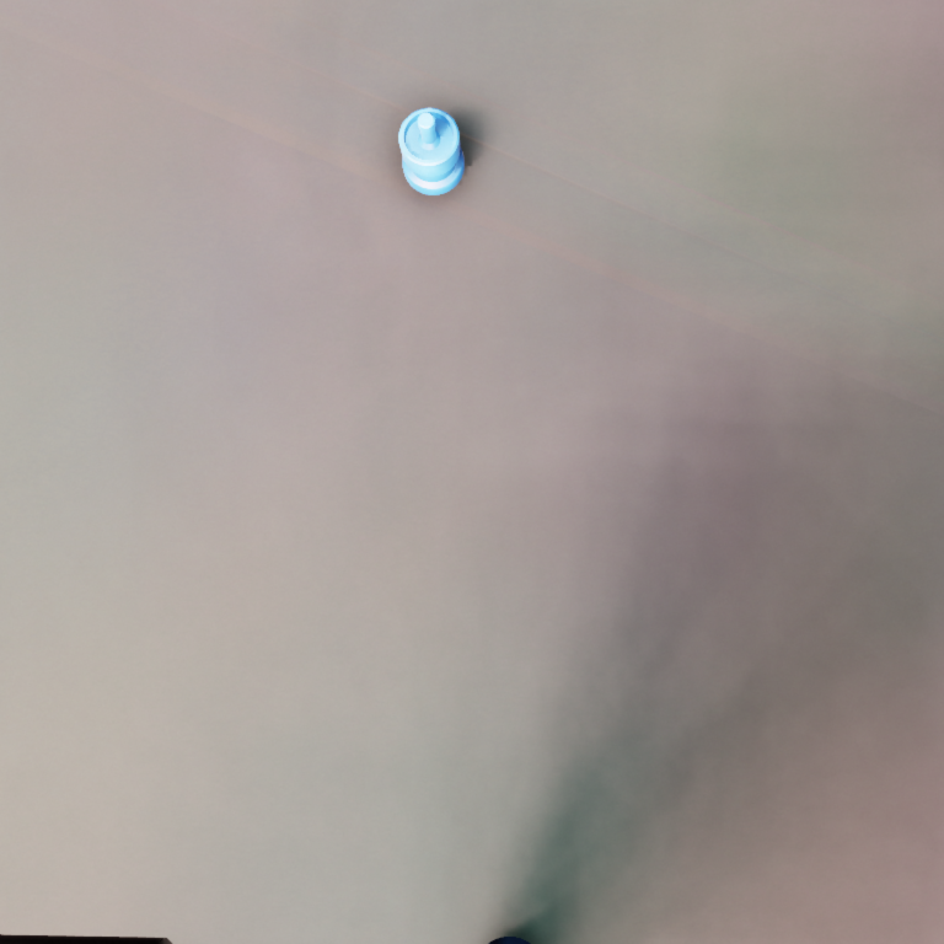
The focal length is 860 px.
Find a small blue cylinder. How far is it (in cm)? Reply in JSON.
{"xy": [425, 128], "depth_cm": 17.9}
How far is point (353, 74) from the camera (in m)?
0.203
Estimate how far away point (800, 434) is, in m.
0.192
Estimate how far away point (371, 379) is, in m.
0.196
